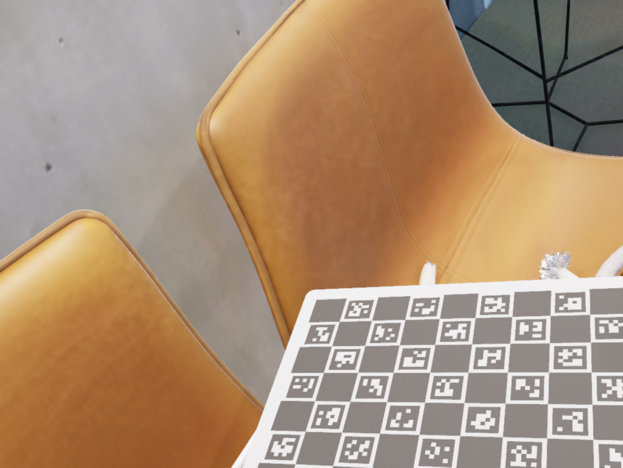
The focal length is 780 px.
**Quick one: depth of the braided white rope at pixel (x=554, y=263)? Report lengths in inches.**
around 25 in

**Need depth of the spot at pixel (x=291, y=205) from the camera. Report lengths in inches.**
around 21 in

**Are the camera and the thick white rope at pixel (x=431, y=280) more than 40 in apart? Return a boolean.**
false

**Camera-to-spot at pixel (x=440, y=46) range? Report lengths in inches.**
around 28 in

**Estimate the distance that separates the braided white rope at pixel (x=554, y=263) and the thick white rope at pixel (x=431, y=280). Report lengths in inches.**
around 4 in

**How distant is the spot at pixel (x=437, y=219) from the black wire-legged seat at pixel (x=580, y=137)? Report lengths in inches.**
around 58 in

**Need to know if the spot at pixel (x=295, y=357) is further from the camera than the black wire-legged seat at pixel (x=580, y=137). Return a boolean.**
false

